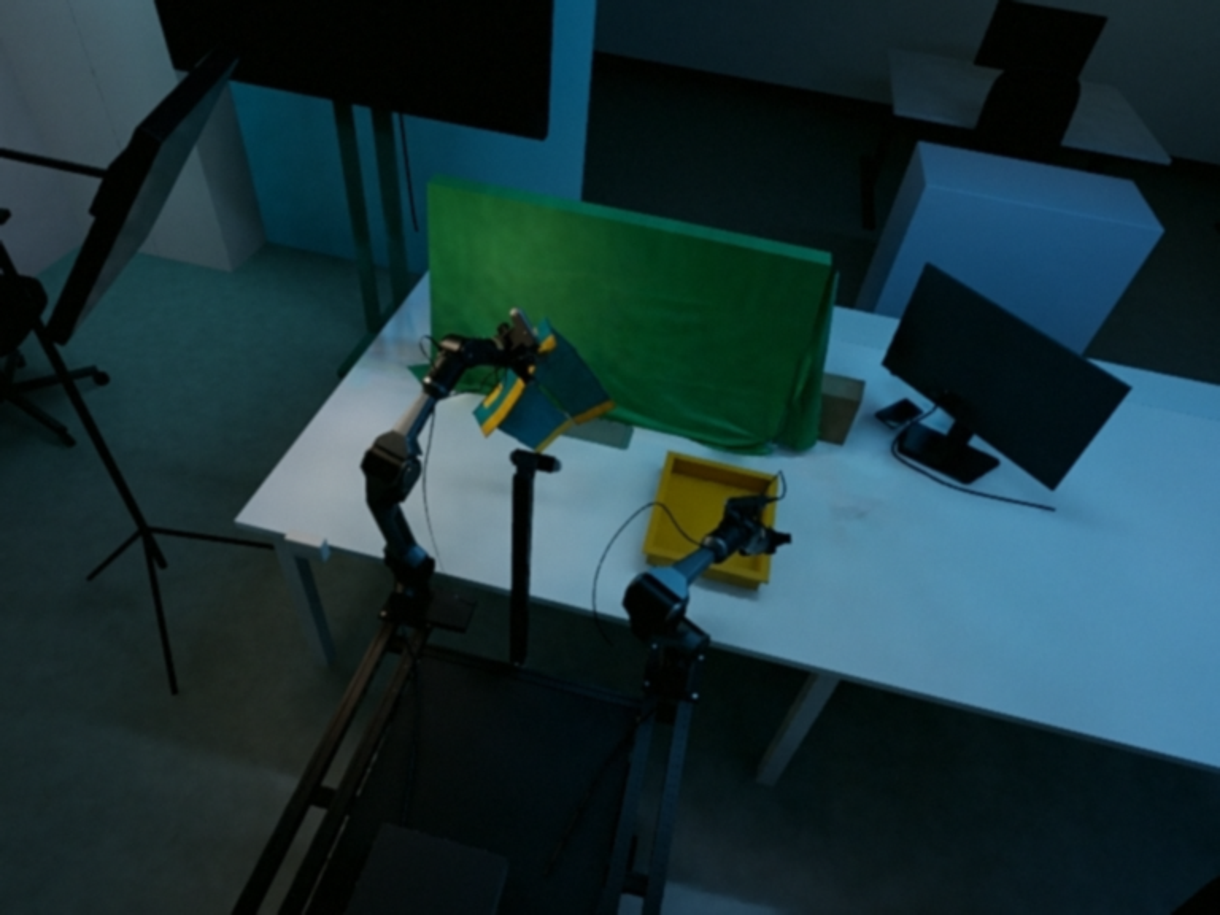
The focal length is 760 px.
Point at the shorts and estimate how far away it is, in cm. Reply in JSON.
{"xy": [540, 429], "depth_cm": 190.2}
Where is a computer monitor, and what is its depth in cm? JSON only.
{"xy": [974, 362], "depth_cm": 208.9}
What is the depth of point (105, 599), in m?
2.444
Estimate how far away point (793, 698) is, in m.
2.440
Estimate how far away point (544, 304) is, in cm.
197.9
